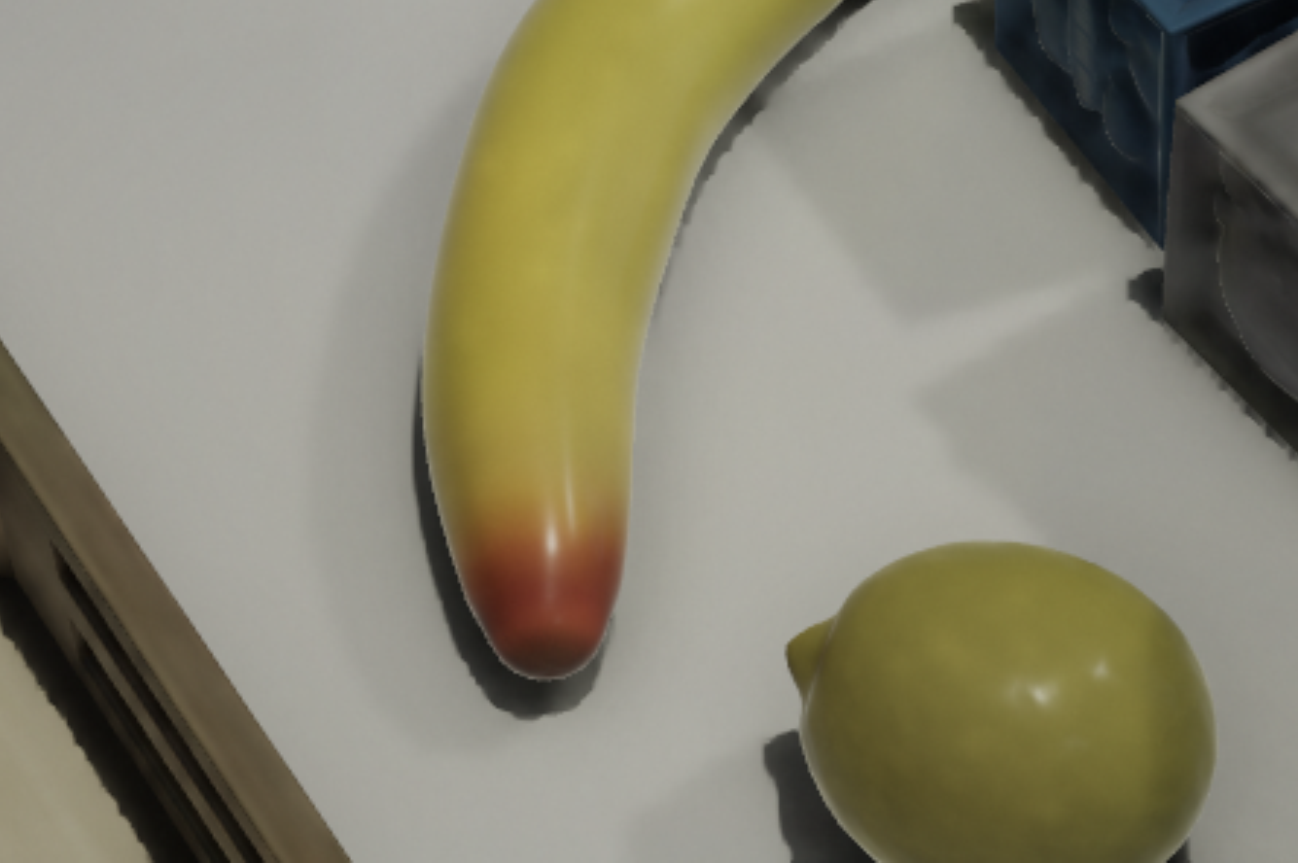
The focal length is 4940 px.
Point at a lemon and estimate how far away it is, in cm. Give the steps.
Pixel: (934, 712)
Edge pixels: (802, 701), (1213, 701)
Span in the image = 1213 - 802 = 411 px
Physical span ≈ 5.9 cm
Distance = focal length * physical span / span in the image = 4940 * 5.9 / 411 = 70.9 cm
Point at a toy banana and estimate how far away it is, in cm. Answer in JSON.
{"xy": [684, 24], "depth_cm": 80.0}
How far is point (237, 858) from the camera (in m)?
0.707
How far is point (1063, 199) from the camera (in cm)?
81.6
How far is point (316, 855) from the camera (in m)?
0.679
